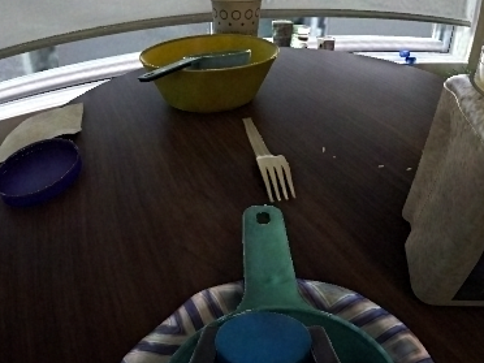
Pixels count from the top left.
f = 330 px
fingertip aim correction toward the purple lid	left: 8 inches and up: 3 inches
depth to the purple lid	11 inches
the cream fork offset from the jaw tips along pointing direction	7 inches
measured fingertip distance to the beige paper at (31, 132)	15 inches
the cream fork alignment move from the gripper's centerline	right: 0 inches and up: 3 inches
